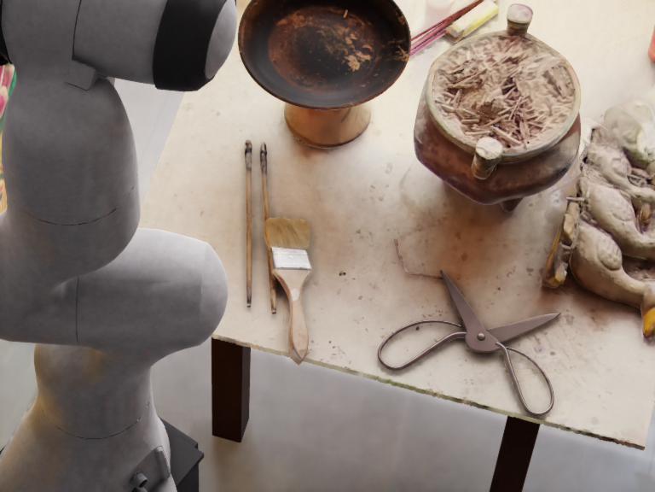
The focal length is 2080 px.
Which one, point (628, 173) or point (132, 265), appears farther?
point (628, 173)

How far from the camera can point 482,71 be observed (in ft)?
7.354

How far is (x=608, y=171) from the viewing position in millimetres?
2317

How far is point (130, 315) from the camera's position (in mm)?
1825

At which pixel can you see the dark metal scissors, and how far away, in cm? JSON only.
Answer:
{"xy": [474, 329], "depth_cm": 224.4}

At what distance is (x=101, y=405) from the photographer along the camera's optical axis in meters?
1.953

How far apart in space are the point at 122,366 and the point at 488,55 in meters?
0.608

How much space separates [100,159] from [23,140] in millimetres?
61

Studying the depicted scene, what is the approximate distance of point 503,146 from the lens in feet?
7.222

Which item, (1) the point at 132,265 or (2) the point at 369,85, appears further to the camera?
(2) the point at 369,85

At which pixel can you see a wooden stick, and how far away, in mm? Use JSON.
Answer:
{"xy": [264, 185], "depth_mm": 2338}

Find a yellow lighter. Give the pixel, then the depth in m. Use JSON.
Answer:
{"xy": [455, 29], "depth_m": 2.468}

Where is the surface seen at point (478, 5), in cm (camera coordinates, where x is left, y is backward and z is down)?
(-18.0, -249.0, -28.7)

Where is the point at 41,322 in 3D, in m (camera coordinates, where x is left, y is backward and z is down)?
(0.252, -1.828, 0.067)

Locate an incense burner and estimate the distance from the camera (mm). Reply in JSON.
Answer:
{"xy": [470, 133], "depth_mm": 2216}

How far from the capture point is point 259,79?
2.253 metres

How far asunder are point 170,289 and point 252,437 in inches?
36.88

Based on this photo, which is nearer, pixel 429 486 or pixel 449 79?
pixel 449 79

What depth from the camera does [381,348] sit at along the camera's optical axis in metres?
2.233

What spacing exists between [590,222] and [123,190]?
0.757 m

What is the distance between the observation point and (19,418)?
8.954ft

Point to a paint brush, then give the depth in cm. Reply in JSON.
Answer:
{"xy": [294, 239], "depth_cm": 229.4}
